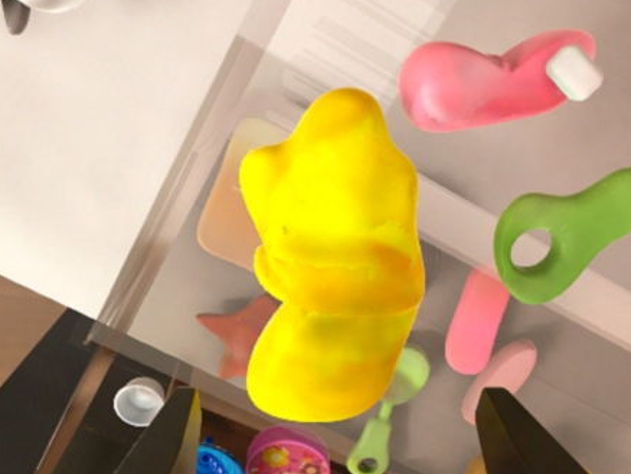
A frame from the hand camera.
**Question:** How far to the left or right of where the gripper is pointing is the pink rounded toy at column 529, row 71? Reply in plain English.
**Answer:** For the pink rounded toy at column 529, row 71: 0.039 meters to the right.

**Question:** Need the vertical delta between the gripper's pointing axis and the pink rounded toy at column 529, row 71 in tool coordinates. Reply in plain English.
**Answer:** Go 0.058 meters up.

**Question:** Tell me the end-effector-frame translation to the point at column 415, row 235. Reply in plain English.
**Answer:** The TCP reaches the point at column 415, row 235 after a tool-frame translation of 0.020 meters to the right, 0.019 meters up and 0.032 meters forward.

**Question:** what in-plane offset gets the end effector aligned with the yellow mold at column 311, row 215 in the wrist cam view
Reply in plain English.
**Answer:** Move 0.005 meters to the left and 0.027 meters up.

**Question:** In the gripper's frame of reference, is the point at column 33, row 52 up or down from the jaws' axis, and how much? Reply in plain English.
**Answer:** Move 0.025 meters up.

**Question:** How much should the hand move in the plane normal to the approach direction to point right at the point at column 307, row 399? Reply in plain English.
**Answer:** To line the gripper up with the point at column 307, row 399 in its own frame, it should move 0.006 meters to the left and 0.021 meters down.

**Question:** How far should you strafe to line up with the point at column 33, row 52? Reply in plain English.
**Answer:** That's 0.132 meters to the left.

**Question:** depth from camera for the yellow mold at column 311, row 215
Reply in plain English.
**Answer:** It's roughly 0.111 meters from the lens.

